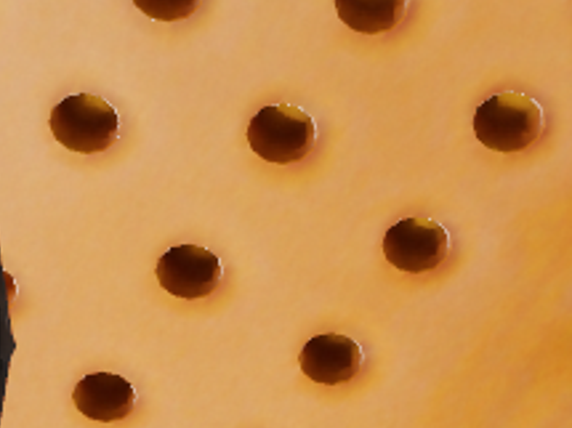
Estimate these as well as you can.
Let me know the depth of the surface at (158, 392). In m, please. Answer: 0.225
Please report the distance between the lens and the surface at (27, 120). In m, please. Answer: 0.204
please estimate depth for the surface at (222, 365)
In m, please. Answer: 0.222
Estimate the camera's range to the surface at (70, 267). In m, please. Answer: 0.215
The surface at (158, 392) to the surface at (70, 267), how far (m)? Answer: 0.020
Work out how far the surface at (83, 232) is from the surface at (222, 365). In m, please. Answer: 0.024
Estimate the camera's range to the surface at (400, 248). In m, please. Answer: 0.216
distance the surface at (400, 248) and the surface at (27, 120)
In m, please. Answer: 0.045
